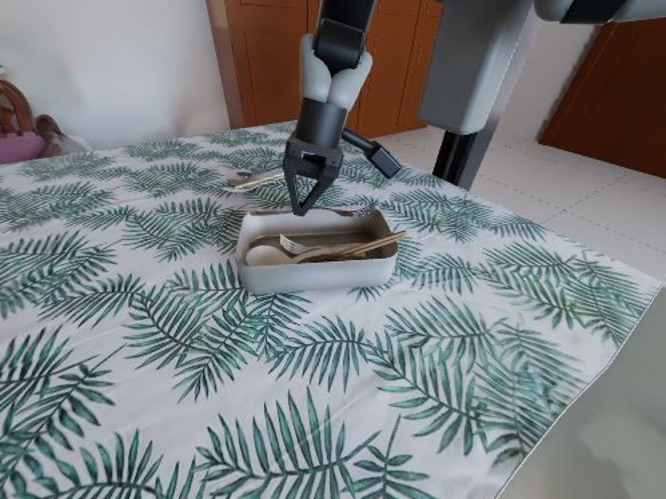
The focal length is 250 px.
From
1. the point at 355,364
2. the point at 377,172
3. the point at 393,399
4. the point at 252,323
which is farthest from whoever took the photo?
the point at 377,172

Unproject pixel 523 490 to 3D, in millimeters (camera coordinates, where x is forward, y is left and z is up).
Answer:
(225, -149, -187)

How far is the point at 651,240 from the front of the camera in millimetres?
1381

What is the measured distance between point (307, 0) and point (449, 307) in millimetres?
1984

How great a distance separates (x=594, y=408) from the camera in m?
0.27

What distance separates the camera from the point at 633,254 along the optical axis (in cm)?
129.3

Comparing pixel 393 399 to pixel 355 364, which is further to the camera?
pixel 355 364

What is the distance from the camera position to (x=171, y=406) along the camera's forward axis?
244 mm

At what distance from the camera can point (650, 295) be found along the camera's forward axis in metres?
0.38

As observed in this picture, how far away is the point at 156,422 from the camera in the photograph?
0.770 feet

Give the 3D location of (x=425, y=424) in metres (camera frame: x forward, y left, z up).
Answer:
(0.250, -0.083, -0.158)

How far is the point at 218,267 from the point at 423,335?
0.970 ft

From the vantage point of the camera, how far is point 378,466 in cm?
22.7

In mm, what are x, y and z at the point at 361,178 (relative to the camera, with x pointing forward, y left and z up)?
(609, -66, 180)

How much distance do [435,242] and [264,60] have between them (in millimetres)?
1710

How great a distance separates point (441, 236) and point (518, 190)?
1.69 meters

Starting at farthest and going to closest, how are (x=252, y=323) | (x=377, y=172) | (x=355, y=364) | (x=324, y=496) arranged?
1. (x=377, y=172)
2. (x=252, y=323)
3. (x=355, y=364)
4. (x=324, y=496)

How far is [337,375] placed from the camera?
276 mm

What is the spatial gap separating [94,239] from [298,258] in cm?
35.2

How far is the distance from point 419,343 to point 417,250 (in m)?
0.17

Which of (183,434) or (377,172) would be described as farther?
(377,172)

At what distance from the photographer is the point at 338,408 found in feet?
0.83

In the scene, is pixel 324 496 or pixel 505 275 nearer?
pixel 324 496
